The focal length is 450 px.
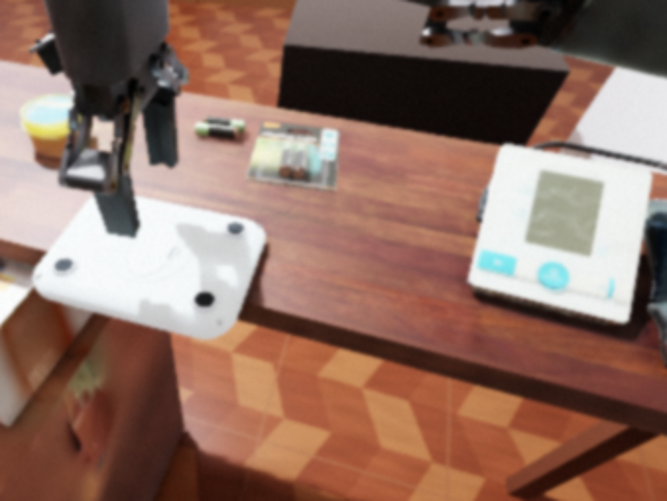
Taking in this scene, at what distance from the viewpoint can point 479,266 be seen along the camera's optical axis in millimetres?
415

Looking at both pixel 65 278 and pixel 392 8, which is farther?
pixel 392 8

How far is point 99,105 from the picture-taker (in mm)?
258

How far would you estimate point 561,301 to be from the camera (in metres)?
0.41

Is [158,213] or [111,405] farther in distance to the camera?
[111,405]

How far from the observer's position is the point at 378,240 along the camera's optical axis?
1.462 feet

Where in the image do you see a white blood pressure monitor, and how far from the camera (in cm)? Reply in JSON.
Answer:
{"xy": [575, 246], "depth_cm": 43.1}

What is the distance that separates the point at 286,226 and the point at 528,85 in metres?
0.91

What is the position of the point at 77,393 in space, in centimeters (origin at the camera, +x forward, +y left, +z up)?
(43.6, 29.7, -16.3)

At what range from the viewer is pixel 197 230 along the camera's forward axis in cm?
38.7

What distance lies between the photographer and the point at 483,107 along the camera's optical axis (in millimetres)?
1199

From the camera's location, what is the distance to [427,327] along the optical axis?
381 millimetres

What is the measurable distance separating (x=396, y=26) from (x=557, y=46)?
3.427ft

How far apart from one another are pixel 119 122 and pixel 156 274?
0.445 ft

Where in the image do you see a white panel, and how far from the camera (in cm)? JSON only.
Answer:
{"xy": [140, 256], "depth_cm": 35.1}

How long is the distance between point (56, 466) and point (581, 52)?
0.56 meters

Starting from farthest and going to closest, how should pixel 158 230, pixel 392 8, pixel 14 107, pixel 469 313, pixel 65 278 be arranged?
pixel 392 8 > pixel 14 107 > pixel 469 313 > pixel 158 230 > pixel 65 278

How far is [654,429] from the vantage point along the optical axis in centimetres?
38.4

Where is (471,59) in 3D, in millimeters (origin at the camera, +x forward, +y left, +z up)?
(1139, -252, 391)
